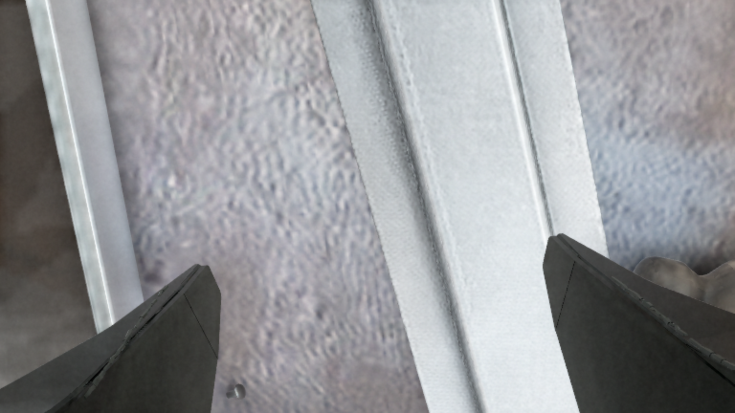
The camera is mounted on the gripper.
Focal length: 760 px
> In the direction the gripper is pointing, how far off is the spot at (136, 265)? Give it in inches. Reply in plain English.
The spot at (136, 265) lies ahead of the gripper tips, along the gripper axis, by 3.3 in.
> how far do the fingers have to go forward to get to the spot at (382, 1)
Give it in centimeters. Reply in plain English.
The remaining forward travel before the fingers are even with the spot at (382, 1) is 12.9 cm.
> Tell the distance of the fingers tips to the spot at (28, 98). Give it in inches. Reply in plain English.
The straight-line distance between the gripper tips and the spot at (28, 98) is 7.4 in.
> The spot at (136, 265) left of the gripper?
yes
